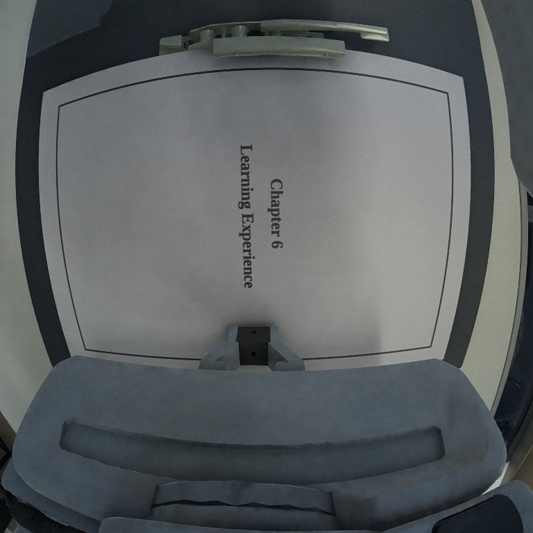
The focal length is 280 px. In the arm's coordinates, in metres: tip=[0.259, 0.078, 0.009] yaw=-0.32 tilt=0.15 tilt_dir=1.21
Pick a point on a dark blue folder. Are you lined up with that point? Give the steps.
Dark blue folder: pixel (82, 32)
Going straight down, the gripper lands at: (255, 331)
Error right in the picture: about -0.124 m
Error up in the picture: about 0.215 m
Picture right, in the arm's axes = (cos(yaw), sin(yaw)) = (cos(-0.32), sin(-0.32)) = (0.949, -0.315)
Picture up, in the arm's axes = (-sin(yaw), cos(yaw)) = (0.315, 0.949)
Move = error right * picture right + error up * picture up = -0.124 * (0.949, -0.315) + 0.215 * (0.315, 0.949) = (-0.050, 0.243) m
Target = tip + move = (0.259, 0.078) + (-0.050, 0.243) = (0.209, 0.321) m
Distance to move = sqrt((-0.050)^2 + 0.243^2) = 0.248 m
Lined up (within 0.02 m)? 0.248 >= 0.02, so no
